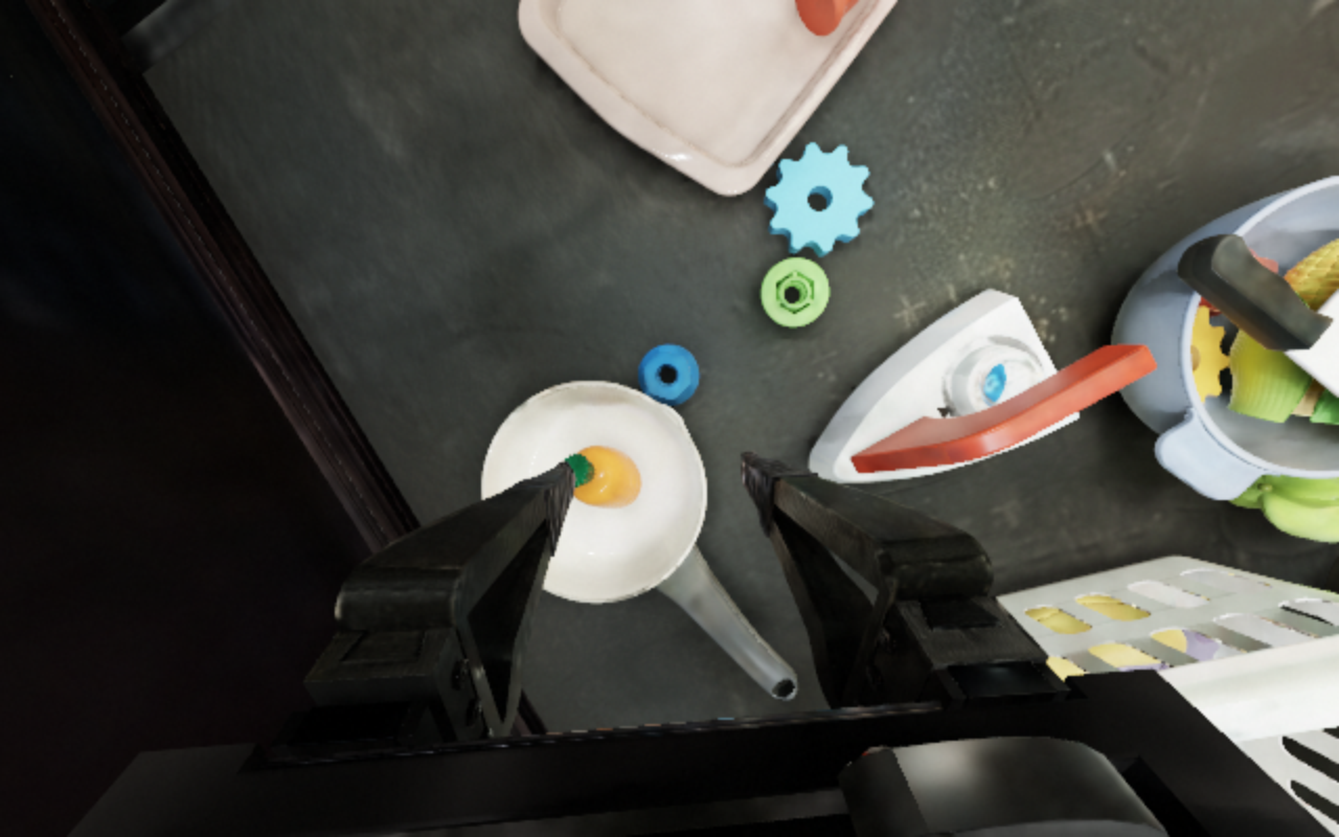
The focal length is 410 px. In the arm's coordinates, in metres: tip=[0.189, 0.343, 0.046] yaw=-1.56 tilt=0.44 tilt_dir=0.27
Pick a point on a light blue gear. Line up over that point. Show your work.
Light blue gear: pixel (848, 187)
Where the gripper would land: (671, 432)
Offset right in the image ≈ 0.092 m
Offset up in the image ≈ 0.124 m
Image right, in the arm's axes = (cos(yaw), sin(yaw)) = (cos(-1.56), sin(-1.56)) = (0.011, -1.000)
Image up, in the arm's axes = (-sin(yaw), cos(yaw)) = (1.000, 0.011)
Move = offset right × image right + offset up × image up = 0.092 × (0.011, -1.000) + 0.124 × (1.000, 0.011) = (0.125, -0.091) m
Goal = tip + move = (0.189, 0.343) + (0.125, -0.091) = (0.314, 0.252) m
Distance to move = √(0.125² + (-0.091)²) = 0.155 m
Lined up before the move (within 0.02 m)? 0.155 ≥ 0.02, so no
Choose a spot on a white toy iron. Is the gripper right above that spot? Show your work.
White toy iron: pixel (971, 404)
Where the gripper would land: (671, 432)
Offset right in the image ≈ 0.143 m
Offset up in the image ≈ 0.015 m
Image right, in the arm's axes = (cos(yaw), sin(yaw)) = (cos(-1.56), sin(-1.56)) = (0.011, -1.000)
Image up, in the arm's axes = (-sin(yaw), cos(yaw)) = (1.000, 0.011)
Move = offset right × image right + offset up × image up = 0.143 × (0.011, -1.000) + 0.015 × (1.000, 0.011) = (0.017, -0.143) m
Goal = tip + move = (0.189, 0.343) + (0.017, -0.143) = (0.206, 0.200) m
Distance to move = √(0.017² + (-0.143)²) = 0.144 m
Lined up (within 0.02 m)? 0.144 ≥ 0.02, so no
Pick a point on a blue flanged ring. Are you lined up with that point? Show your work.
Blue flanged ring: pixel (683, 363)
Where the gripper would land: (671, 432)
Offset right in the image ≈ 0.007 m
Offset up in the image ≈ 0.038 m
Image right, in the arm's axes = (cos(yaw), sin(yaw)) = (cos(-1.56), sin(-1.56)) = (0.011, -1.000)
Image up, in the arm's axes = (-sin(yaw), cos(yaw)) = (1.000, 0.011)
Move = offset right × image right + offset up × image up = 0.007 × (0.011, -1.000) + 0.038 × (1.000, 0.011) = (0.038, -0.007) m
Goal = tip + move = (0.189, 0.343) + (0.038, -0.007) = (0.227, 0.336) m
Distance to move = √(0.038² + (-0.007)²) = 0.039 m
Lined up (within 0.02 m)? 0.039 ≥ 0.02, so no
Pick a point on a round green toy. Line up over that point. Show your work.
Round green toy: pixel (808, 306)
Where the gripper would land: (671, 432)
Offset right in the image ≈ 0.073 m
Offset up in the image ≈ 0.065 m
Image right, in the arm's axes = (cos(yaw), sin(yaw)) = (cos(-1.56), sin(-1.56)) = (0.011, -1.000)
Image up, in the arm's axes = (-sin(yaw), cos(yaw)) = (1.000, 0.011)
Move = offset right × image right + offset up × image up = 0.073 × (0.011, -1.000) + 0.065 × (1.000, 0.011) = (0.066, -0.072) m
Goal = tip + move = (0.189, 0.343) + (0.066, -0.072) = (0.255, 0.271) m
Distance to move = √(0.066² + (-0.072)²) = 0.098 m
Lined up before the move (within 0.02 m)? 0.098 ≥ 0.02, so no
